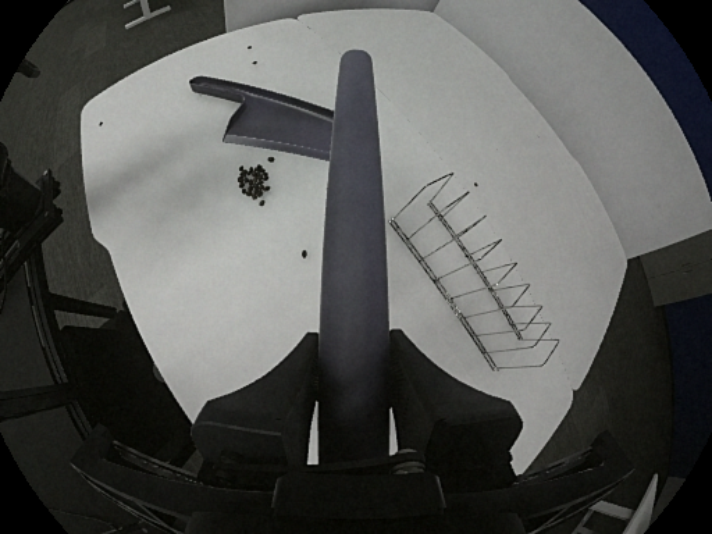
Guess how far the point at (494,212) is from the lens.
46.7 centimetres

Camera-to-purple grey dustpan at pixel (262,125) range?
38.9 centimetres

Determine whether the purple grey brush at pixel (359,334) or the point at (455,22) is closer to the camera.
the purple grey brush at pixel (359,334)

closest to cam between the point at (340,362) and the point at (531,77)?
the point at (340,362)

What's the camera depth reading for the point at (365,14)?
57.4 centimetres

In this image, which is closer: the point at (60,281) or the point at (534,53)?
the point at (534,53)

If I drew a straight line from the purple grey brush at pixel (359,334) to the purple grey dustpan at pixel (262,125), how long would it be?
42.1 centimetres

